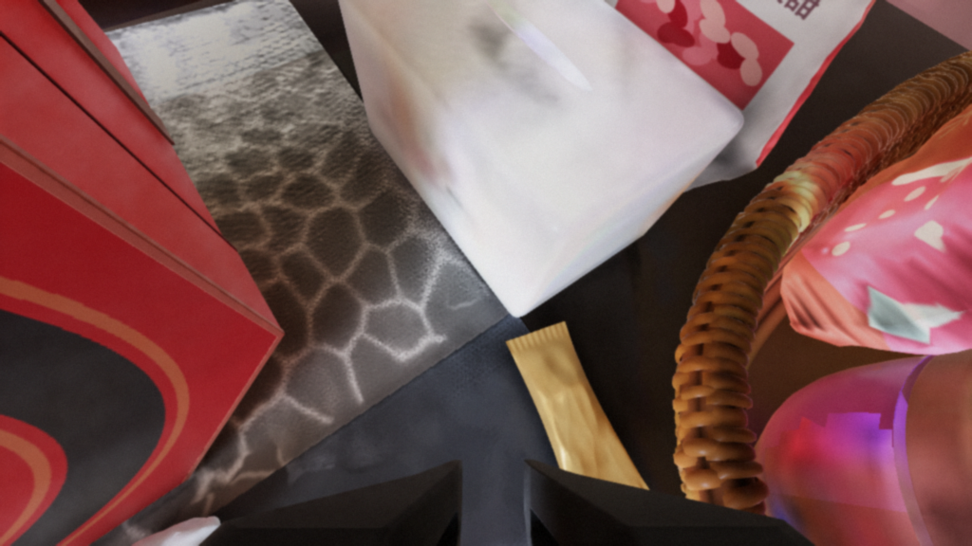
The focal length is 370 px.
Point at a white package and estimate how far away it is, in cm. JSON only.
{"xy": [526, 136], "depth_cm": 13.1}
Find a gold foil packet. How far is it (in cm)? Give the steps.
Pixel: (601, 446)
Opposite edges: (546, 431), (599, 404)
Span in pixels = sqrt((599 - 546)^2 + (431 - 404)^2) = 59 px
True span ≈ 2.8 cm
Distance = focal length * true span / span in pixels = 370 * 2.8 / 59 = 17.6 cm
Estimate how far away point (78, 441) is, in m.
0.093
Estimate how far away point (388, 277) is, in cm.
20.6
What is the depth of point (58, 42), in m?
0.090
